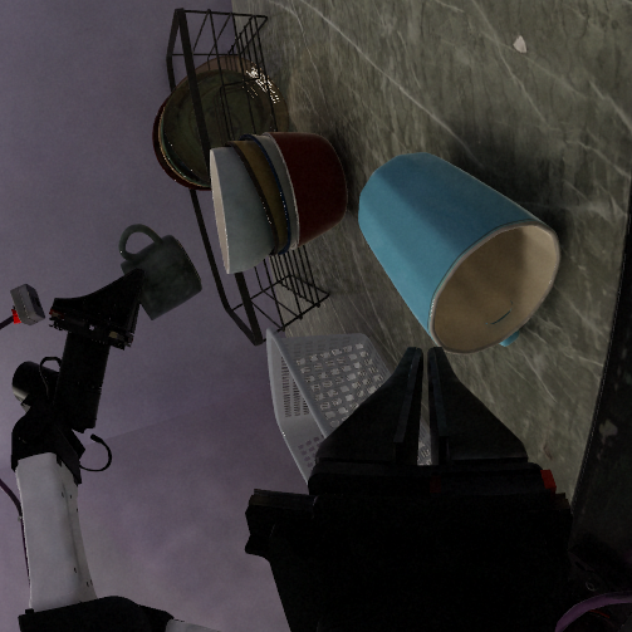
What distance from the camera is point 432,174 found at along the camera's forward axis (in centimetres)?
25.4

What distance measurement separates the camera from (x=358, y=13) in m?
0.34

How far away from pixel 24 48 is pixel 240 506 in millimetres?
822

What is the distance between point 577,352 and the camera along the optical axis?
0.26m

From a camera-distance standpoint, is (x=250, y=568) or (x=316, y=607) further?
(x=250, y=568)

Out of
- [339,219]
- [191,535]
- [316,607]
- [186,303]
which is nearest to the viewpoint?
[316,607]

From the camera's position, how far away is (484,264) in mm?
292

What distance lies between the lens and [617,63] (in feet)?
0.53

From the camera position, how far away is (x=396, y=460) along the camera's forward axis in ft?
0.46

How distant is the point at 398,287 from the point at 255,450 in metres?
0.79

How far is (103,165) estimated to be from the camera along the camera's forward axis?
765mm

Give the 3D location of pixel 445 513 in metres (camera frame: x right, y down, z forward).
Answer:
(0.028, 0.048, 0.111)

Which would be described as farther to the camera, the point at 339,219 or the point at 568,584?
the point at 339,219

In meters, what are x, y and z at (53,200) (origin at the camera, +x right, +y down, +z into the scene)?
(-0.450, -0.162, 0.761)

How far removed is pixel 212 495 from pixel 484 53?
86.5 cm

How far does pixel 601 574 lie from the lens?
28.5 centimetres

